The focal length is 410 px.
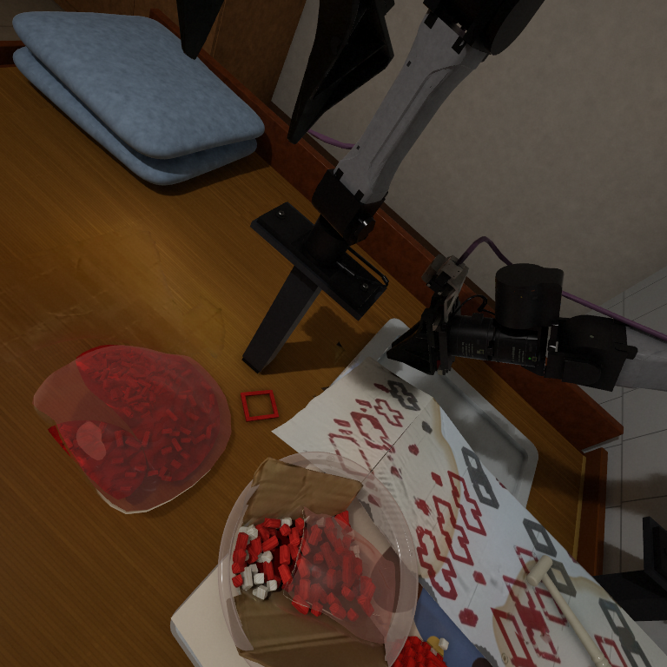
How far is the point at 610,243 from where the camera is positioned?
181.9cm

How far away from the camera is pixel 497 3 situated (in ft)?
1.193

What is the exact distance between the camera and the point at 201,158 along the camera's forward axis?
1.101 m

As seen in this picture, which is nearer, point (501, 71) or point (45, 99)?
point (45, 99)

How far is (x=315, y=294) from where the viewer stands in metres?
0.723

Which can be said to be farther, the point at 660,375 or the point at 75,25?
the point at 75,25

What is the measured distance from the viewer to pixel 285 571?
366mm

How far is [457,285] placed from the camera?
0.507 metres

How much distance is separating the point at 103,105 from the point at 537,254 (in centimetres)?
185.1

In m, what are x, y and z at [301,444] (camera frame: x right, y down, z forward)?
(-0.038, 0.133, 0.496)

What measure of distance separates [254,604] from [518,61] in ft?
6.686

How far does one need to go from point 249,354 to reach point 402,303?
0.569m

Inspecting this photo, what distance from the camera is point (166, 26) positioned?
4.222 feet

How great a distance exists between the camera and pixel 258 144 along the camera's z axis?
133.0 cm

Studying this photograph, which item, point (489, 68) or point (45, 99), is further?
point (489, 68)

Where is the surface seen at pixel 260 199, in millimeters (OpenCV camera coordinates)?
(-216, -400, 1232)

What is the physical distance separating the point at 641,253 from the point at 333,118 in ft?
5.260

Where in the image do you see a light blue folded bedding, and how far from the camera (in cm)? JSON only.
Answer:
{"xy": [187, 134], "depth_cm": 100.5}
